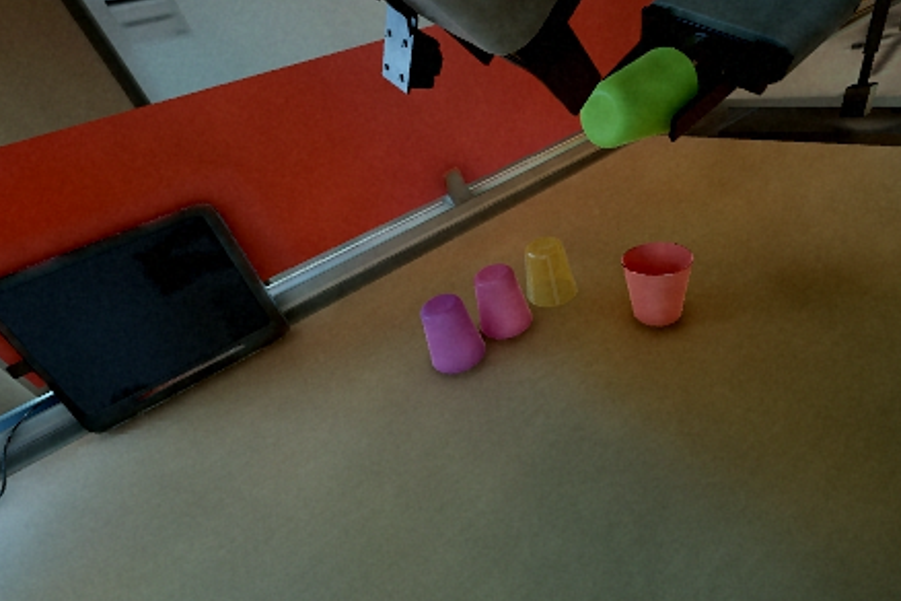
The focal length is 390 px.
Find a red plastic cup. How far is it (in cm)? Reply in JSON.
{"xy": [651, 278], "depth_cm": 42.0}
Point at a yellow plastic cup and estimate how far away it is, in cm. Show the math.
Pixel: (548, 266)
Endpoints: (548, 237), (553, 306)
Size in the image = √((553 - 548)² + (306 - 237)²) = 69 px
True size ≈ 9.8 cm
Distance = focal length · true size / size in the image = 390 · 9.8 / 69 = 55.4 cm
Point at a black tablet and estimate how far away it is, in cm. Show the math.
Pixel: (116, 303)
Endpoints: (92, 242), (174, 397)
Size in the image = √((174 - 92)² + (397 - 242)²) = 175 px
True size ≈ 25.1 cm
Distance = focal length · true size / size in the image = 390 · 25.1 / 175 = 55.9 cm
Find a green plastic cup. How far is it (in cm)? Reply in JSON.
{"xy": [616, 105], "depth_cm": 31.8}
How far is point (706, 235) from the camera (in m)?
0.60
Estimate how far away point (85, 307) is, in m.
0.55
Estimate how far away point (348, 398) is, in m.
0.51
